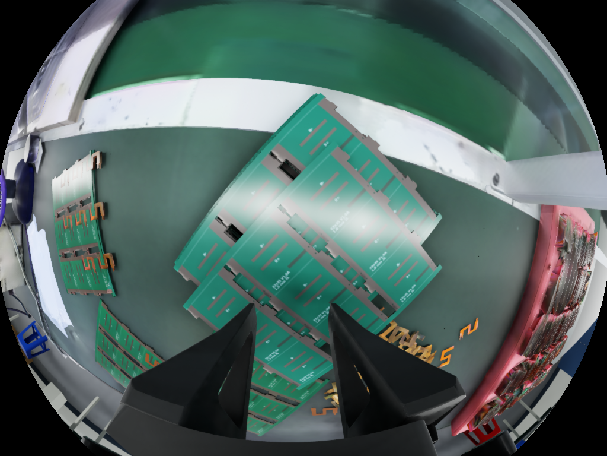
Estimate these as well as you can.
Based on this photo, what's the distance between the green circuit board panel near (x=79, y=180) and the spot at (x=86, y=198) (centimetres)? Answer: 2.4cm
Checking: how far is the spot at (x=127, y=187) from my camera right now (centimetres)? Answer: 13.8cm
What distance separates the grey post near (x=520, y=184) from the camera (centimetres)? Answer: 12.3cm
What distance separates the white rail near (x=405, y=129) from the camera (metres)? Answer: 0.137m
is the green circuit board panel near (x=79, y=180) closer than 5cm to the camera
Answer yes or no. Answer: no
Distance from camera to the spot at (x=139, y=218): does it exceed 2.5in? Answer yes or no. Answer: yes
